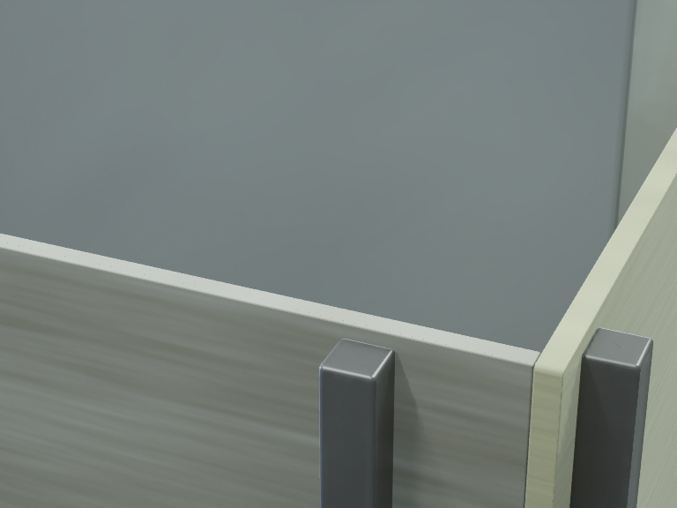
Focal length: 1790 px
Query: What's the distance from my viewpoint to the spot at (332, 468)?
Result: 23.3 inches
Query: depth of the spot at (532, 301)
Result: 32.7 inches
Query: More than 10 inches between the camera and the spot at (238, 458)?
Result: yes
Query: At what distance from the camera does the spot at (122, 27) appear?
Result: 33.4 inches
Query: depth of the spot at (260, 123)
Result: 33.2 inches
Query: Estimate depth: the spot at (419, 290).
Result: 33.6 inches
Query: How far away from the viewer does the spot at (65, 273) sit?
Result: 24.7 inches
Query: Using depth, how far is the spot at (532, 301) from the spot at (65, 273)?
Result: 10.9 inches
